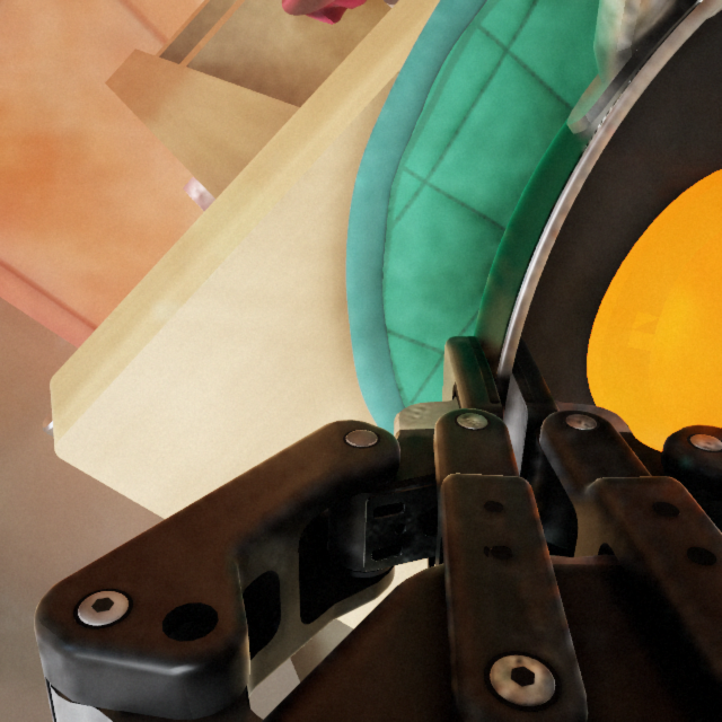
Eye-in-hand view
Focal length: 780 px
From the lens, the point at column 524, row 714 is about 6.7 cm away.
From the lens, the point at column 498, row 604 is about 7.9 cm away.
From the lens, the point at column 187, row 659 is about 7.8 cm away.
